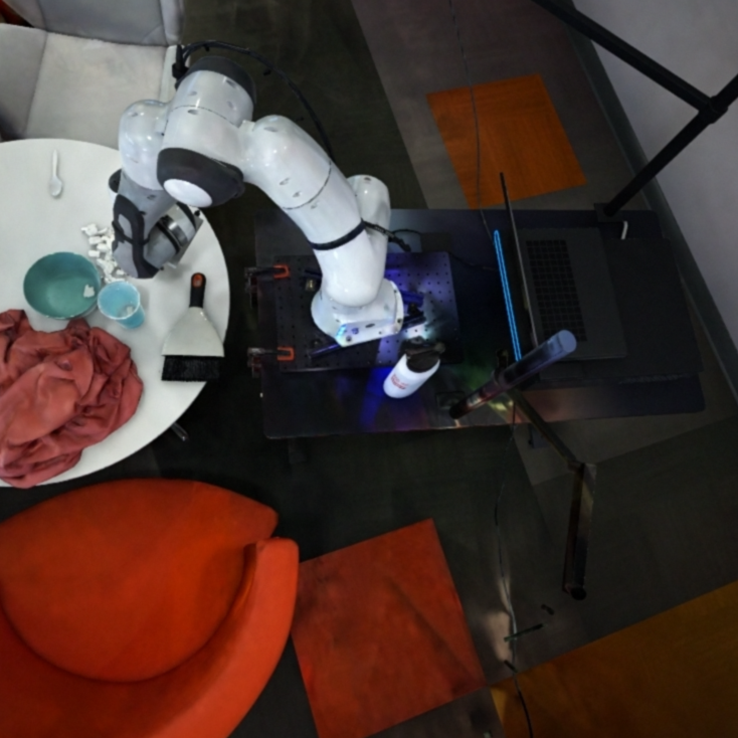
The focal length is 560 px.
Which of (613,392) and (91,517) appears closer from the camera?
(613,392)

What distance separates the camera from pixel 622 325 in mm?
1412

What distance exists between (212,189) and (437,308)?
30.27 inches

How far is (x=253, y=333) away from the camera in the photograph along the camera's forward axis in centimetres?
221.8

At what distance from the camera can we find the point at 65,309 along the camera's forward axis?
4.551 ft

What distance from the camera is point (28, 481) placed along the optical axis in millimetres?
1251

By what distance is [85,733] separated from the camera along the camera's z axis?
4.090ft

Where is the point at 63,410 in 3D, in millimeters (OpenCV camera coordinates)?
(-675, 92, 1245)

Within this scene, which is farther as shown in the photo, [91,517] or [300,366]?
[91,517]

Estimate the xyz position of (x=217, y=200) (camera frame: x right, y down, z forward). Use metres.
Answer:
(-0.216, -0.240, 0.806)

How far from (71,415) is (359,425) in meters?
0.647

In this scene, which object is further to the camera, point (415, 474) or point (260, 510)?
point (415, 474)

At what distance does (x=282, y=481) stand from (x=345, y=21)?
2165 millimetres

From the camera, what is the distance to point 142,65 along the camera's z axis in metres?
1.939

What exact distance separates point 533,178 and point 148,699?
8.102 ft

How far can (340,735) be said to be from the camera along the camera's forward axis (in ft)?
6.200

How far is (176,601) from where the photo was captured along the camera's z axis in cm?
154.6
